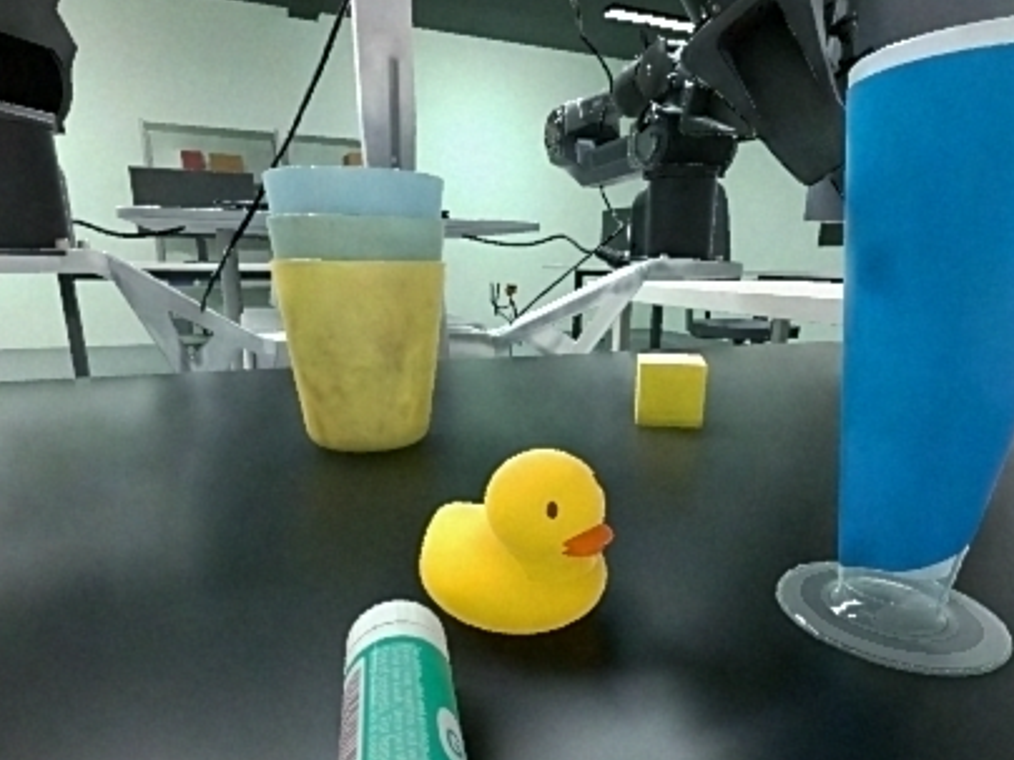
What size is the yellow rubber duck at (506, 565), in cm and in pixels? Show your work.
Real span ≈ 4.3 cm
Opposite edges: (446, 609), (602, 496)
Apparent span = √((602 - 446)² + (609 - 496)²) = 193 px
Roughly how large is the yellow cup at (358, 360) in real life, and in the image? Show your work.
Real span ≈ 8.1 cm
Opposite edges: (358, 261), (358, 451)
Apparent span = 451 - 261 = 190 px
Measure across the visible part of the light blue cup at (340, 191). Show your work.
Real span ≈ 7.0 cm
Opposite edges: (266, 189), (441, 194)
Apparent span = √((441 - 266)² + (194 - 189)²) = 175 px
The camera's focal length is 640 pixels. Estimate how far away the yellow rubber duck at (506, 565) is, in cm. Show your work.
Distance = focal length × real span / apparent span = 640 × 4.3 / 193 = 14.3 cm
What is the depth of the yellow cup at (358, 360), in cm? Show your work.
Distance = focal length × real span / apparent span = 640 × 8.1 / 190 = 27.3 cm
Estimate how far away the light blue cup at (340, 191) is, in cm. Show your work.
Distance = focal length × real span / apparent span = 640 × 7.0 / 175 = 25.6 cm
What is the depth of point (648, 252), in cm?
69.2
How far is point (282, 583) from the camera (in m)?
0.172
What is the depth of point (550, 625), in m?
0.141
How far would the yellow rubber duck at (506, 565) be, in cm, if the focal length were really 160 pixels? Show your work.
Distance = focal length × real span / apparent span = 160 × 4.3 / 193 = 3.6 cm
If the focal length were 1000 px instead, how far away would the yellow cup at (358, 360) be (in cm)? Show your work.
Distance = focal length × real span / apparent span = 1000 × 8.1 / 190 = 42.6 cm
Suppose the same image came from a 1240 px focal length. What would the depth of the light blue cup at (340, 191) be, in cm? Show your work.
Distance = focal length × real span / apparent span = 1240 × 7.0 / 175 = 49.6 cm
